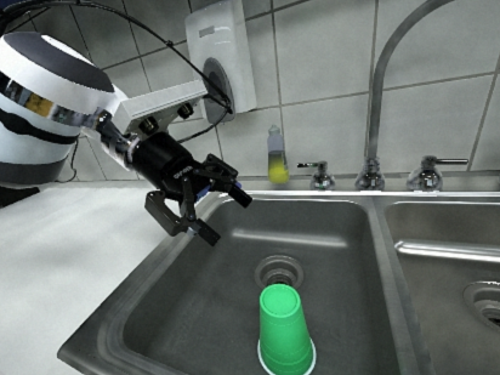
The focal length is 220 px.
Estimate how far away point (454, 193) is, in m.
0.44
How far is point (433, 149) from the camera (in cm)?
51.1
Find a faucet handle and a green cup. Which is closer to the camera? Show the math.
Faucet handle: pixel (427, 160), depth ≈ 45.0 cm
Green cup: pixel (285, 362), depth ≈ 32.0 cm
Depths: 32.0 < 45.0
Answer: green cup
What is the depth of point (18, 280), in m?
0.46
